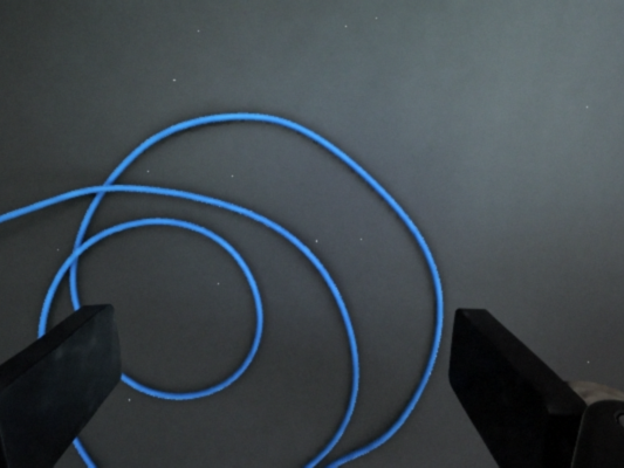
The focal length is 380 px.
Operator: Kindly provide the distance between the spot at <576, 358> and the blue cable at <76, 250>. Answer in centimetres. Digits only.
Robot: 52.6
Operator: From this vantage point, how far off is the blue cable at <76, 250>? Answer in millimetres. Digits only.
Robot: 395
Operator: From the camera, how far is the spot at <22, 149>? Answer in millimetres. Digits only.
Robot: 396
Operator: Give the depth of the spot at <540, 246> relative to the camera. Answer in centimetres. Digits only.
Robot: 37.6
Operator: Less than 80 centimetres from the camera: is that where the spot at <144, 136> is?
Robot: Yes
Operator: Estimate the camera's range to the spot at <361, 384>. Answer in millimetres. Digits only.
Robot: 407
